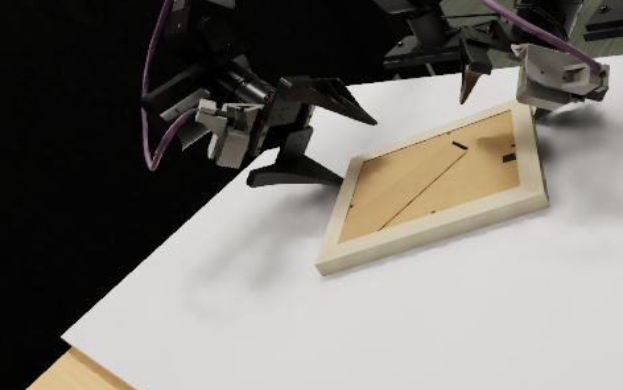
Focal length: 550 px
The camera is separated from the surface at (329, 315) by 54.6cm.
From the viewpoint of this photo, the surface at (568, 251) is 43.0cm away.
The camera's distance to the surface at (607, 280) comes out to 38.7cm.
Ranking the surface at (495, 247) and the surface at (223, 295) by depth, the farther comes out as the surface at (223, 295).
